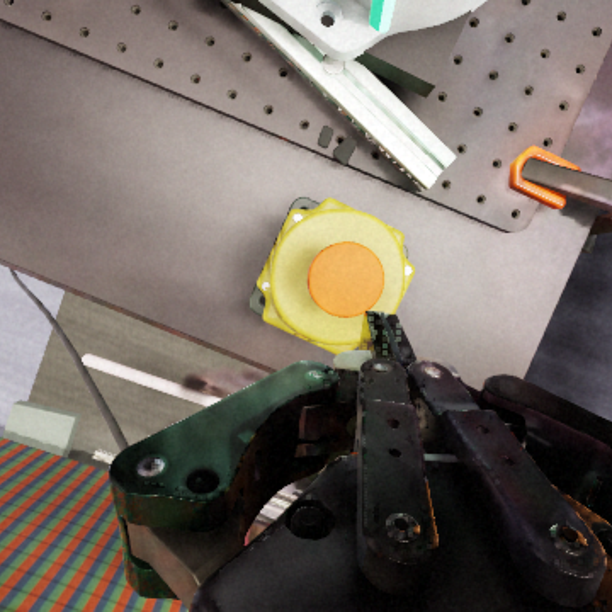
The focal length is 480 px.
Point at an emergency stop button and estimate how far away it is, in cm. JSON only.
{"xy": [335, 277], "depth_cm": 24.1}
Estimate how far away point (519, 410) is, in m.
0.114
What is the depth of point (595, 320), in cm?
119.7
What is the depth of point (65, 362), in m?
1.188
